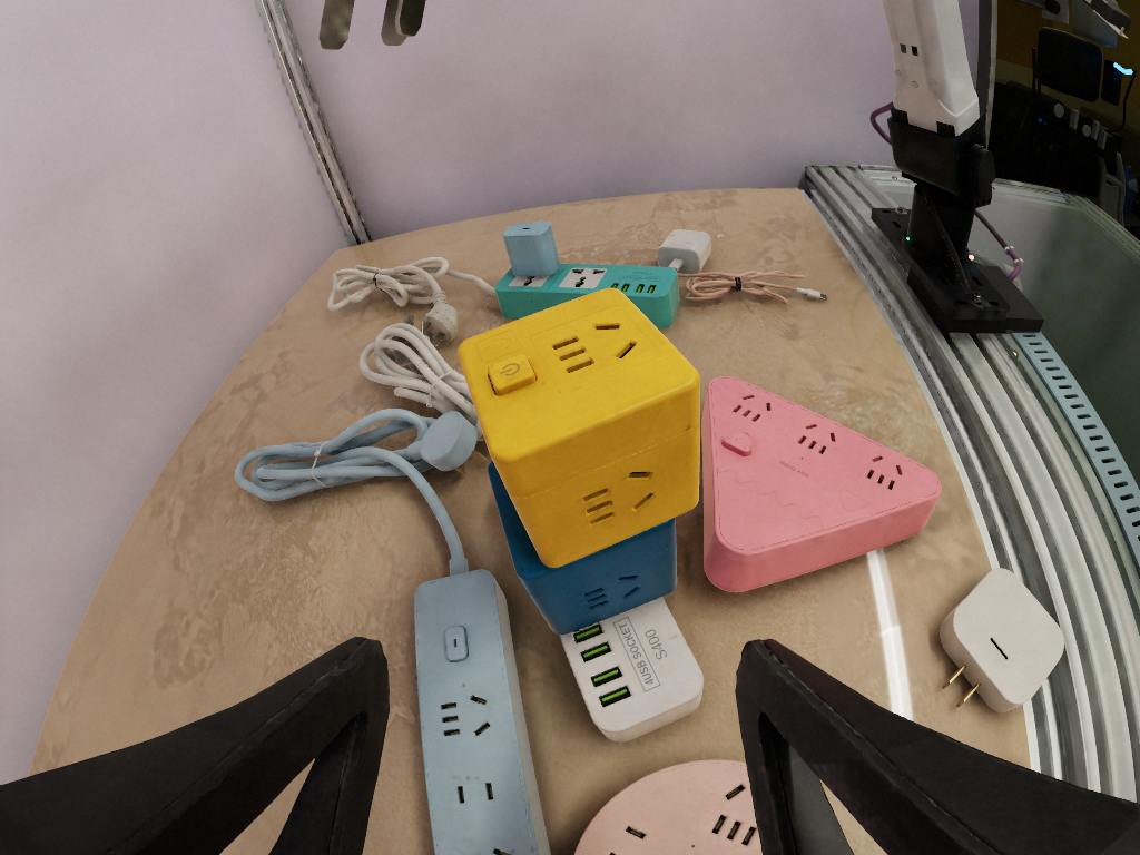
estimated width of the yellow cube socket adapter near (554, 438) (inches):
2.3
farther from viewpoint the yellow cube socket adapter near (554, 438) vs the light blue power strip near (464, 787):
light blue power strip
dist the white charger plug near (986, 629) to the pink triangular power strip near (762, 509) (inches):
5.3
